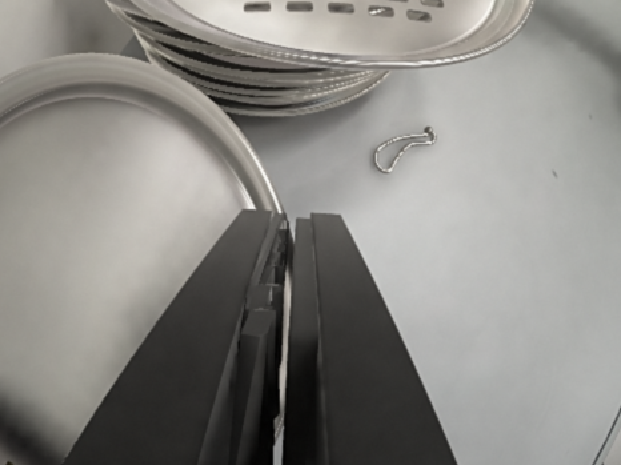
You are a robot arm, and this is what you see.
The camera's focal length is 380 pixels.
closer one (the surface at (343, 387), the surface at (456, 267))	the surface at (343, 387)
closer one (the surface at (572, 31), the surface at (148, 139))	the surface at (148, 139)
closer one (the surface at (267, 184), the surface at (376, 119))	the surface at (267, 184)
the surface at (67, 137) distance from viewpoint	3.7 inches
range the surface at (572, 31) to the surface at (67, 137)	13.2 inches
